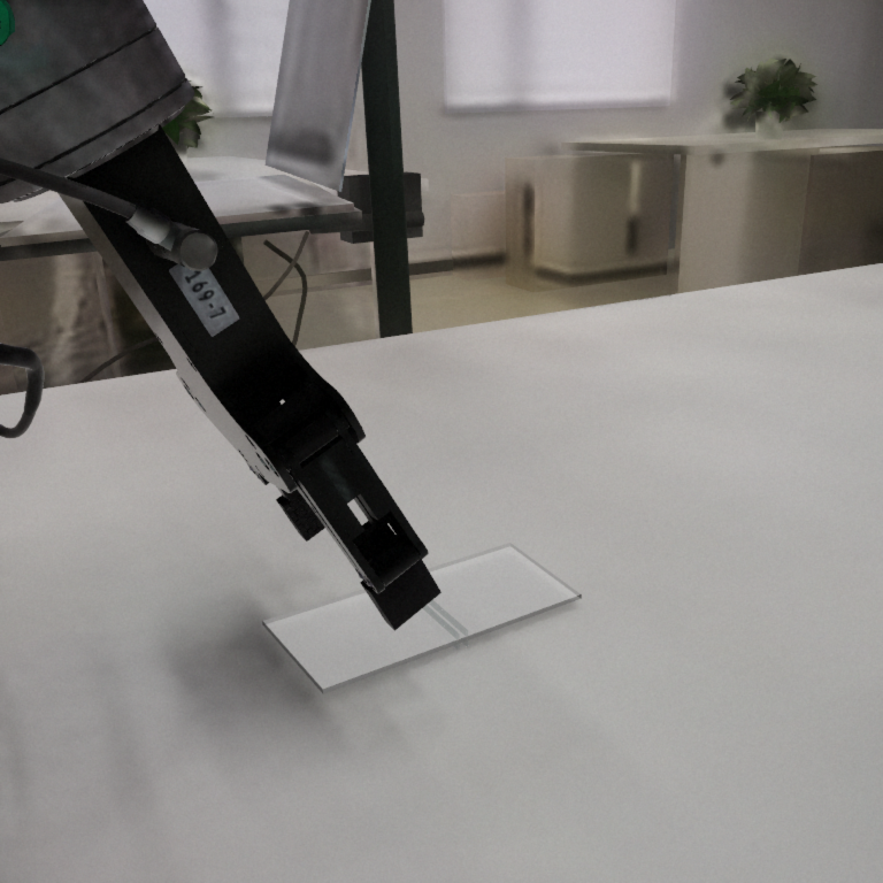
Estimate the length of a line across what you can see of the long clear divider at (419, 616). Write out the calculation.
Actual size: about 10.4 cm
Edge pixels: (291, 657), (554, 574)
Size in pixels = sqrt((554 - 291)^2 + (657 - 574)^2) = 276 px
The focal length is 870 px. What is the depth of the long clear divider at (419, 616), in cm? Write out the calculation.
Depth = focal length * actual size / size in pixels = 870 * 10.4 / 276 = 32.8 cm
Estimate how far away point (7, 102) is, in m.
0.185
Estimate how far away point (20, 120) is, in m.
0.187
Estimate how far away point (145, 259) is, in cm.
21.2
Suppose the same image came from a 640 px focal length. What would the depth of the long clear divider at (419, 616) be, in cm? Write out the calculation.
Depth = focal length * actual size / size in pixels = 640 * 10.4 / 276 = 24.1 cm
